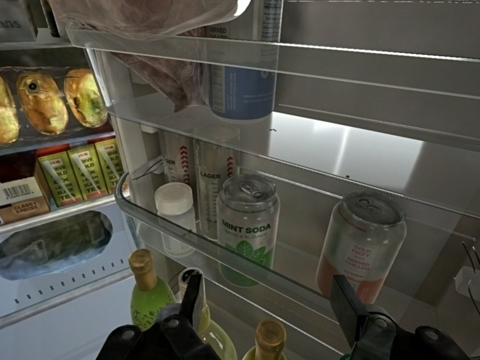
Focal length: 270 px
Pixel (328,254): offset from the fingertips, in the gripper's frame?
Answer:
Shift 7cm right, 3cm down and 9cm forward.
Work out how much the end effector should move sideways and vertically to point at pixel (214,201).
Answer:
Move 5cm left and 0cm up.
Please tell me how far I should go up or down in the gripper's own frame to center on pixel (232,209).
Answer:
You need 2cm up.
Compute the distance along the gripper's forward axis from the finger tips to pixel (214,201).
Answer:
Pixel (214,201): 16cm.
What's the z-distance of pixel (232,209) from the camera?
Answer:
Looks like 25cm.
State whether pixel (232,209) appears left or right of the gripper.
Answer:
Left, as far as I can tell.
